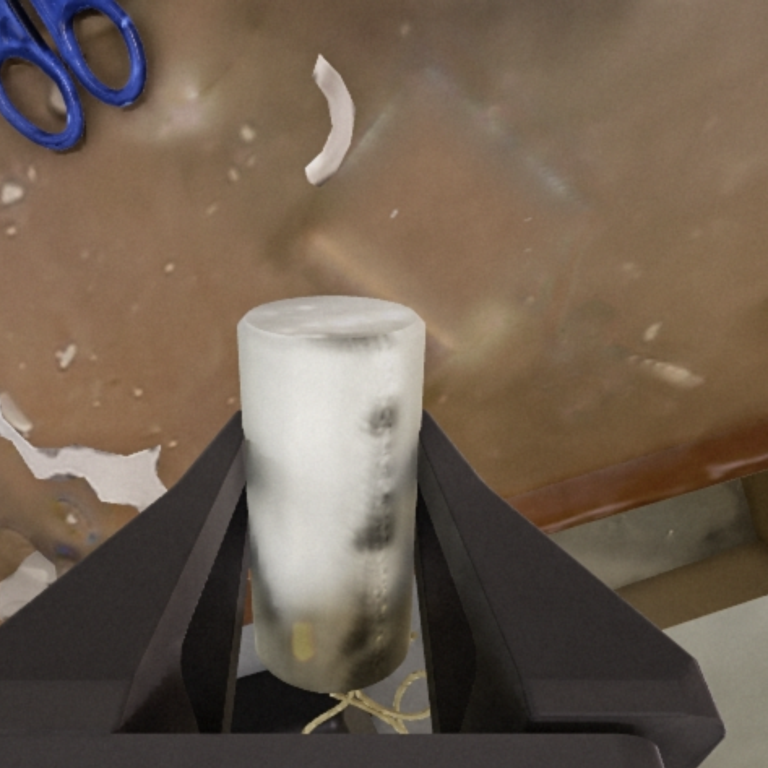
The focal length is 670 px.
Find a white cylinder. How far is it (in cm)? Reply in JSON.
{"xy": [332, 408], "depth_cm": 11.0}
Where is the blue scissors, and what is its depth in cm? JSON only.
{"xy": [12, 21], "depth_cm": 20.5}
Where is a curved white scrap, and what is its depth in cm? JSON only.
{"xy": [340, 122], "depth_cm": 21.8}
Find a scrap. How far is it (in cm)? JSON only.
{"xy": [122, 486], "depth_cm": 26.6}
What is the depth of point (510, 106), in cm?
21.8
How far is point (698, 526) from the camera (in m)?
0.681
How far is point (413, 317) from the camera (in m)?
0.120
